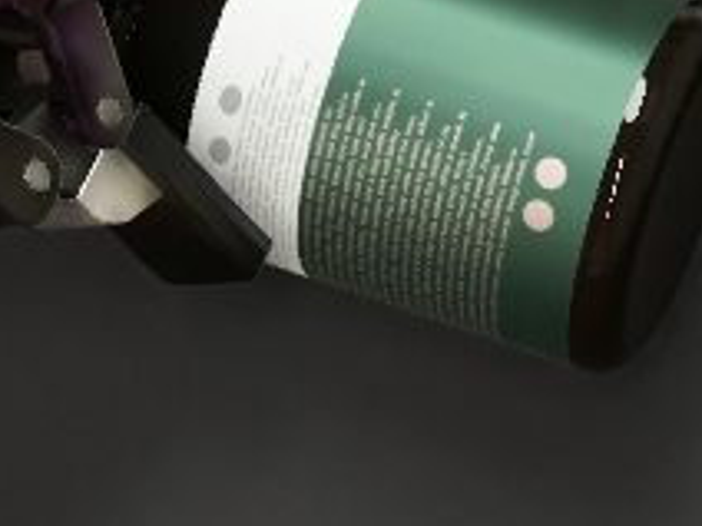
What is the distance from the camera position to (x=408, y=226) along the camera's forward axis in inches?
30.07

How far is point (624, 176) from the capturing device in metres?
0.751

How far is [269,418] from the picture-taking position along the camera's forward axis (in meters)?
0.805

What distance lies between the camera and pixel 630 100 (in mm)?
753

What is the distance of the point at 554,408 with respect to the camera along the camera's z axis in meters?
0.806

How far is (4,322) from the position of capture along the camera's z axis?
816mm

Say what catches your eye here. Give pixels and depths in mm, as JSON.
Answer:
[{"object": "dark green bottle", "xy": [286, 4], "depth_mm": 766}]

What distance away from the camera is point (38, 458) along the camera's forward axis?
80.2 cm

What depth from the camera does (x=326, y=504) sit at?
797 mm
